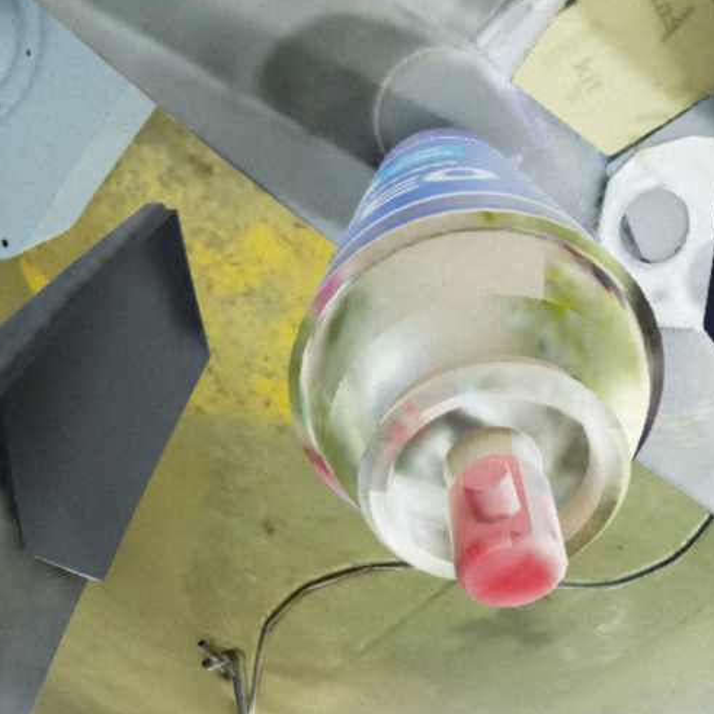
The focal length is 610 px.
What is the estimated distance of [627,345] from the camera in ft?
0.238

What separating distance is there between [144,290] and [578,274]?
0.194 feet

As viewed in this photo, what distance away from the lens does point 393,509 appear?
0.072 m

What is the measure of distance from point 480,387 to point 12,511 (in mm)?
50

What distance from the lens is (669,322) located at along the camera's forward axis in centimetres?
23.3

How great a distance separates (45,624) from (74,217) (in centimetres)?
93.5

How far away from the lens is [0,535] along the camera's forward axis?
5.3 centimetres

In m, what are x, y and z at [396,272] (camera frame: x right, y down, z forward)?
(0.005, -0.011, 0.076)

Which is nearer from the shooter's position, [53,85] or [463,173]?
[463,173]

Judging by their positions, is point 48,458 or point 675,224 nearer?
point 48,458

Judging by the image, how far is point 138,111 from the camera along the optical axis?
2.462 ft

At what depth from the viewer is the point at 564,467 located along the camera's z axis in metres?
0.072

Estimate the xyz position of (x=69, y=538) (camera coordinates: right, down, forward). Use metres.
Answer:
(-0.032, 0.022, 0.062)

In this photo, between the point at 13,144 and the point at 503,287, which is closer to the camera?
the point at 503,287

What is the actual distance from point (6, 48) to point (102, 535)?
2.599ft

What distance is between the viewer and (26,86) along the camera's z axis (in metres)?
0.665

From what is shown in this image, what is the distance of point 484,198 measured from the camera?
83 millimetres
